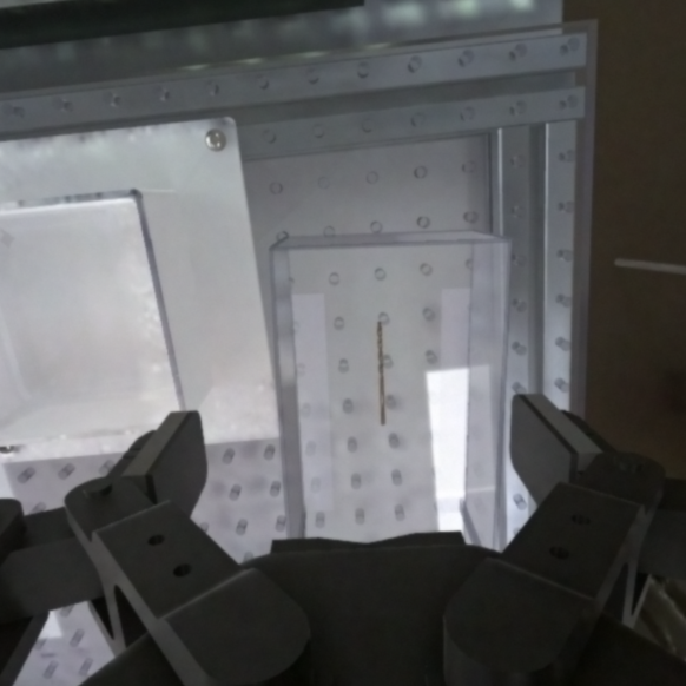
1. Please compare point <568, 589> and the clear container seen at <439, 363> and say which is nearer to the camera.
Pretty sure it's point <568, 589>.
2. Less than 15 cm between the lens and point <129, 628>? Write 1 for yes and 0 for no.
1
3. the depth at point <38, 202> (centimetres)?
The camera is 21.6 cm from point <38, 202>.
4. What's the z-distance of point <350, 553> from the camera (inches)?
Approximately 3.1 in.
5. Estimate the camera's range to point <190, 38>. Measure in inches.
Maybe 11.6 in.
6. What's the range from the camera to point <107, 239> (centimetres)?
I'd estimate 27.0 cm.
